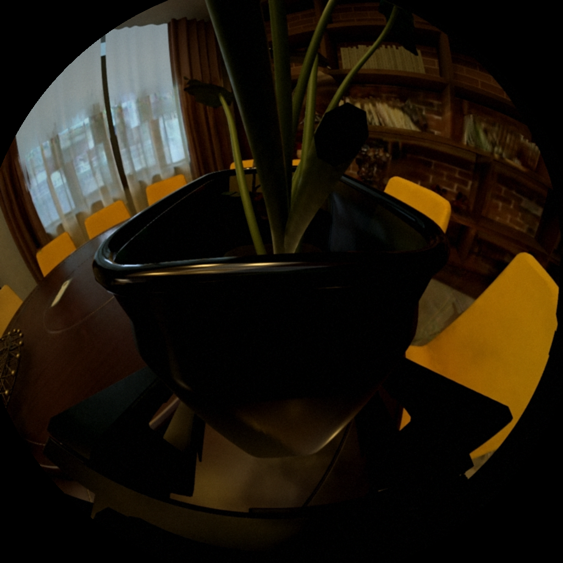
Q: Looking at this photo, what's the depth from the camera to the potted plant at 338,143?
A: 16 millimetres
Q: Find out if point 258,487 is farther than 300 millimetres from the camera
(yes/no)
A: no
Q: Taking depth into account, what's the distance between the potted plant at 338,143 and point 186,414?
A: 102 millimetres
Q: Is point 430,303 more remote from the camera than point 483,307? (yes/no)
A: yes
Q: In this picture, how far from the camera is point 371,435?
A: 66 millimetres
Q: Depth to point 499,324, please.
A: 294 millimetres
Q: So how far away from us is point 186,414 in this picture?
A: 72 millimetres
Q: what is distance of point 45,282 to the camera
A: 522 millimetres
